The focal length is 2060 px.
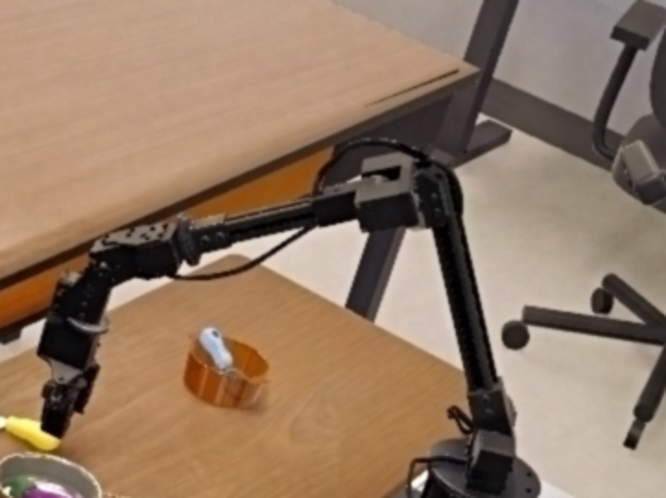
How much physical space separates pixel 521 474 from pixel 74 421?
0.435 meters

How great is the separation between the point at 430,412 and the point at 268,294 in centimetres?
26.2

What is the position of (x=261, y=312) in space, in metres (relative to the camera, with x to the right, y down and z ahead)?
(-0.081, 0.072, 2.312)

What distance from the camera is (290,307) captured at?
7.703 ft

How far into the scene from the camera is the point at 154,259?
1760 millimetres

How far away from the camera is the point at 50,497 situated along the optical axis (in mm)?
1799

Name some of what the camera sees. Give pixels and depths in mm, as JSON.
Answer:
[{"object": "silver pot", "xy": [80, 486], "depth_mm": 1845}]

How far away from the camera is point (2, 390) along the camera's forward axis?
198.5 cm

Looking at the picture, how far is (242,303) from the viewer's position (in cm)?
231.9

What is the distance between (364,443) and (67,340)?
0.409 m

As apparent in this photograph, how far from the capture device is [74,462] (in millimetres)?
1905

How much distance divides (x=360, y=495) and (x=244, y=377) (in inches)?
7.58

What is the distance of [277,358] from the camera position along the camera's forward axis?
222.1cm

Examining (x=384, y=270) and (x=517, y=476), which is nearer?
(x=517, y=476)

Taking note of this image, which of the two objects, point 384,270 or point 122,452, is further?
point 384,270

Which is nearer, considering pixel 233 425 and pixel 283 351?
pixel 233 425

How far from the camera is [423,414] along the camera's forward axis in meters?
2.206

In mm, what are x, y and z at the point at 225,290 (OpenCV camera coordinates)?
(-122, 47, 2337)
